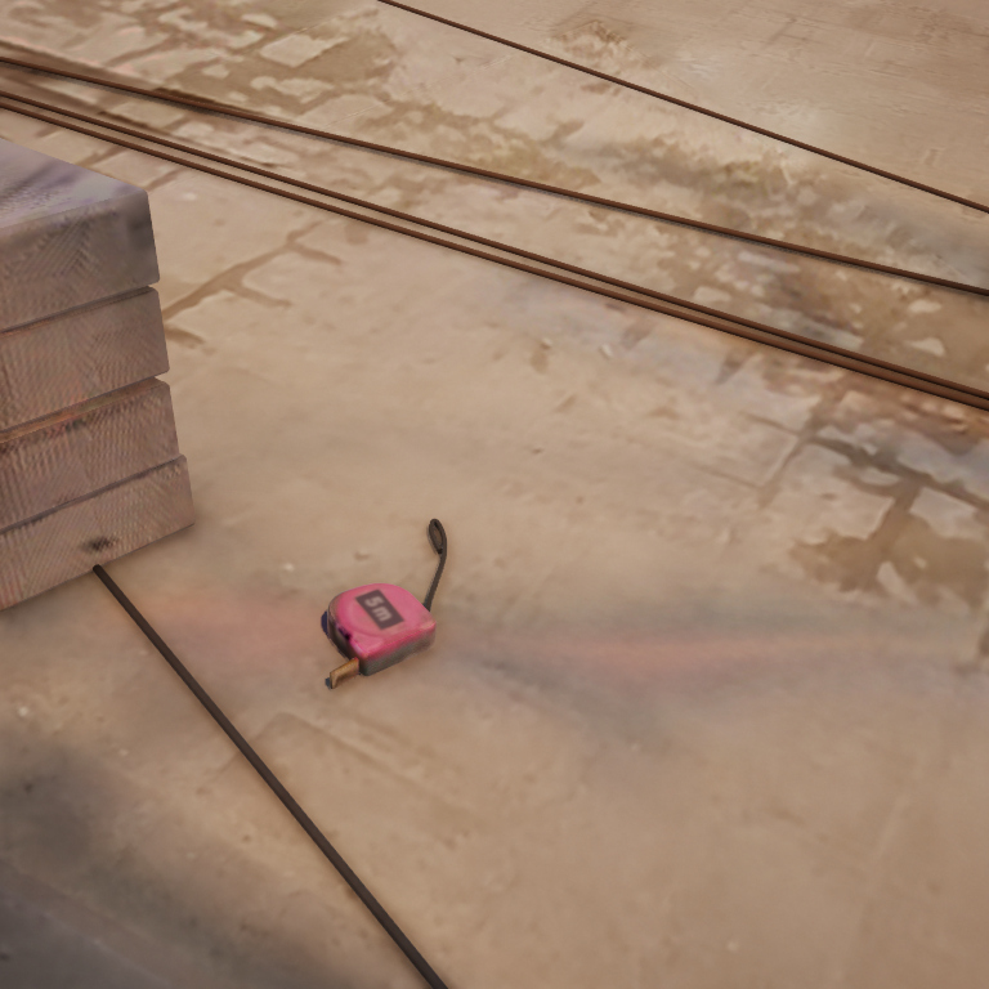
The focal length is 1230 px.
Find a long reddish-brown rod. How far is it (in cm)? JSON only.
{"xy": [366, 219], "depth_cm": 144.6}
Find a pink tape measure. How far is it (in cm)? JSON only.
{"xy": [398, 634], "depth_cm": 90.2}
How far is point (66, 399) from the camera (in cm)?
87.9
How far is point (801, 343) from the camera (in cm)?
129.1
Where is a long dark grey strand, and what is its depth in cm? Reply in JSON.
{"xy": [141, 620], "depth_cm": 93.0}
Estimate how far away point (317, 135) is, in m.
1.62
